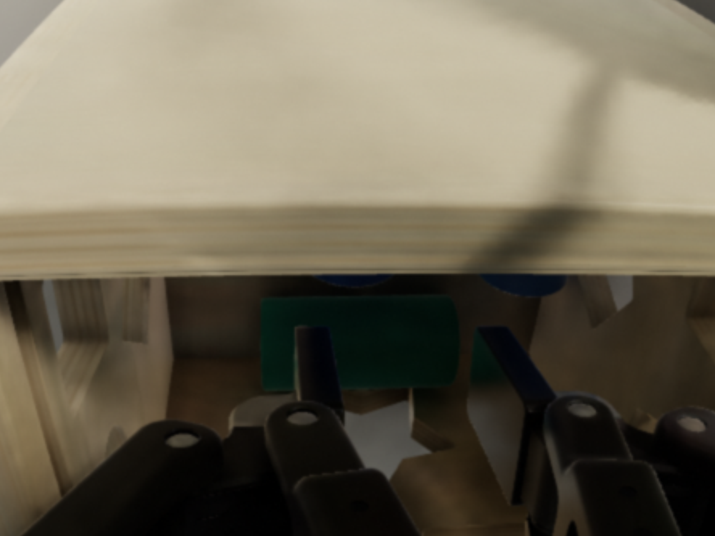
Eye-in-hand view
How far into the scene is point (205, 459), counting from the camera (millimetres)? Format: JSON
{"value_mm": 108}
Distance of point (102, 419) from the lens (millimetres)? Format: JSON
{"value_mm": 143}
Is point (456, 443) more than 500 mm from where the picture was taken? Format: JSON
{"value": false}
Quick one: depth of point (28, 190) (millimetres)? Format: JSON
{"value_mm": 75}
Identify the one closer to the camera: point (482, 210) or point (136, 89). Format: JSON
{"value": "point (482, 210)"}
